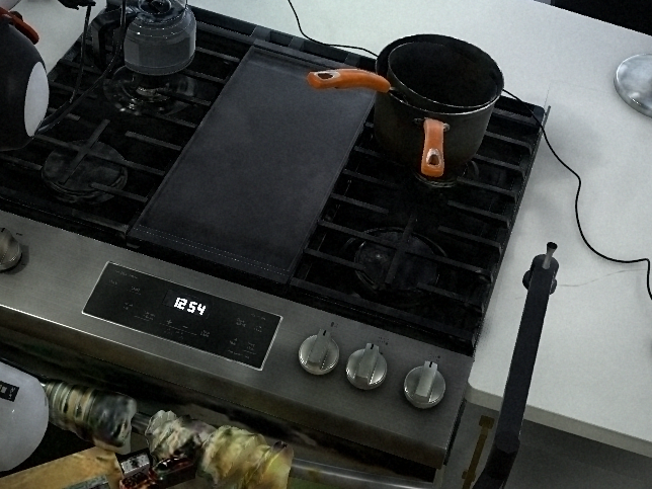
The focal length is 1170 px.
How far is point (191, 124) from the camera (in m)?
1.769
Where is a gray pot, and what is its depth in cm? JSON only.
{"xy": [431, 151], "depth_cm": 153.5}
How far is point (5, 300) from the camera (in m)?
1.541
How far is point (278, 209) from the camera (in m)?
1.667
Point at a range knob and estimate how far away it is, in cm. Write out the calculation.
Pixel: (325, 350)
Endpoints: (301, 366), (336, 342)
Size in pixels = √((336 - 301)² + (366 - 342)²) = 42 px
Real size ≈ 5.4 cm
Depth = focal length · real size / size in pixels = 1170 · 5.4 / 42 = 150.4 cm
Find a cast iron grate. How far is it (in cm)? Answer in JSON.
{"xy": [401, 250], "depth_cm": 163.3}
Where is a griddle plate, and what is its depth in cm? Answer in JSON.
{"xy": [232, 212], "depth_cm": 165.0}
